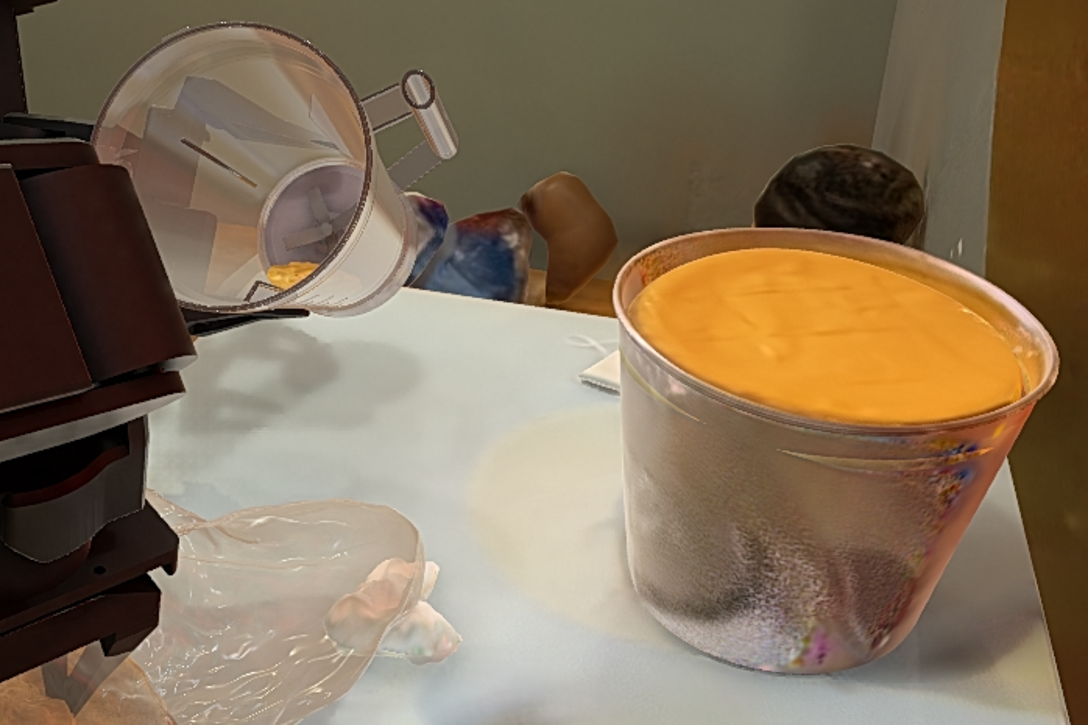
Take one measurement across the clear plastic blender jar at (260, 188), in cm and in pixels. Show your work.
Physical size ≈ 13.1 cm
Endpoints: (223, 313), (305, 39)
Size in pixels = sqrt((305 - 223)^2 + (313 - 39)^2) = 286 px
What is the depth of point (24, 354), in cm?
33.9
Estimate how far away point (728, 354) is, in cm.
63.3
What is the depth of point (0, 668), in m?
0.46
